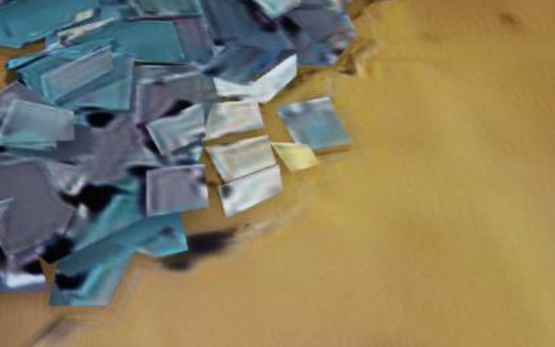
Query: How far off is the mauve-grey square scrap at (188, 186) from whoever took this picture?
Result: It's roughly 14.2 inches from the lens.
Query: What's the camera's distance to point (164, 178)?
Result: It's roughly 14.3 inches from the lens.
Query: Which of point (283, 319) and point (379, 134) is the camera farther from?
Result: Point (379, 134) lies farther out.
